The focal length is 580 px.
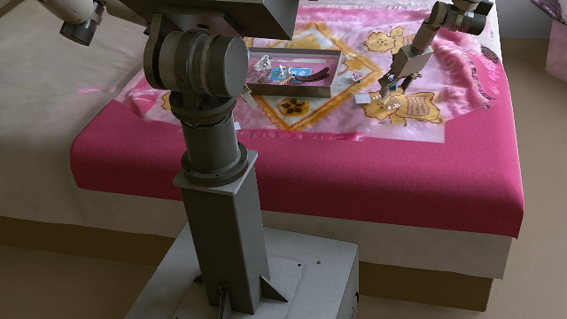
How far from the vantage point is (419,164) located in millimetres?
1451

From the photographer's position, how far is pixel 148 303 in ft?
4.700

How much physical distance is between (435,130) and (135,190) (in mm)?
860

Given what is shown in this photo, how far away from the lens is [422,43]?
1.425 meters

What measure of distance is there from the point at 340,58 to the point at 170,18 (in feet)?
3.011

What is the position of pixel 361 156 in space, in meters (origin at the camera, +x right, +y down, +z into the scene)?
(0.203, -0.008, 1.494)

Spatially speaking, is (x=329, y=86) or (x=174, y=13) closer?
(x=174, y=13)

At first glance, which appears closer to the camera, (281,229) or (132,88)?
(281,229)

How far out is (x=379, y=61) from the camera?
187.1 cm

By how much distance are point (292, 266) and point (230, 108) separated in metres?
0.568

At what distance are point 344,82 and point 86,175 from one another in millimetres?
818

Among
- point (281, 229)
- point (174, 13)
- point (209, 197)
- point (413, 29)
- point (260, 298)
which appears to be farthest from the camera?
point (413, 29)

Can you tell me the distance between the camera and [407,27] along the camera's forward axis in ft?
6.703

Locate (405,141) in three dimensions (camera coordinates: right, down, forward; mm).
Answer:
(322, -48, 1530)

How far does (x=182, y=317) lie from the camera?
137.9cm

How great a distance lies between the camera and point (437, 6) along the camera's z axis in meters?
1.348

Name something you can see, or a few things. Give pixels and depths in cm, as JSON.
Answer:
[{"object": "grey box", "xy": [282, 90], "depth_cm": 173.4}, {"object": "dark purple hair clip", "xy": [304, 79], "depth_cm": 177.7}, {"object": "yellow hoop earrings", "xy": [390, 100], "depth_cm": 166.6}]

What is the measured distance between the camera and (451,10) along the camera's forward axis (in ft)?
4.389
